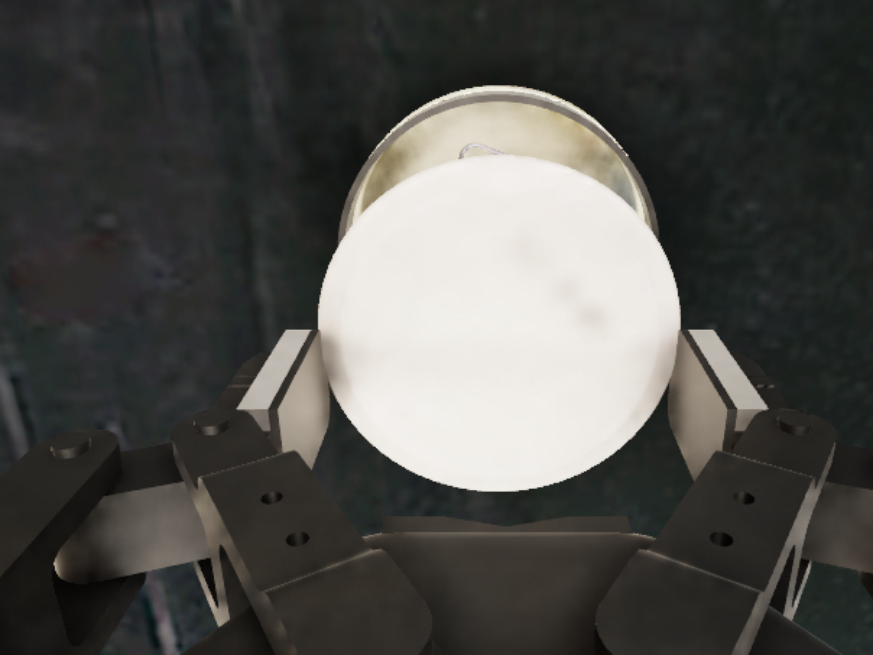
Q: To grasp the white round tin cover located at [495, 321], what opening width is needed? Use cm. Just the number.
A: 7.2
